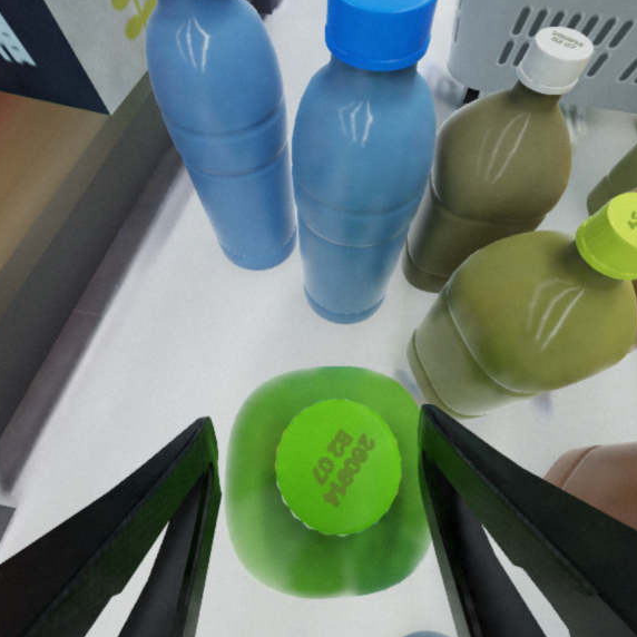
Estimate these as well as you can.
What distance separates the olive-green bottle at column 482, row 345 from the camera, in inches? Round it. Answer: roughly 7 inches
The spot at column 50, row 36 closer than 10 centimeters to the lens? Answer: no
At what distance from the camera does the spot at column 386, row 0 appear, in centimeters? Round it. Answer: roughly 12 centimeters
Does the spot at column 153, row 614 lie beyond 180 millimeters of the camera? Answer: no
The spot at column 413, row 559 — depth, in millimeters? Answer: roughly 127 millimeters
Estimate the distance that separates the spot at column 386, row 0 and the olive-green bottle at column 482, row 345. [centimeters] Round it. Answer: roughly 15 centimeters
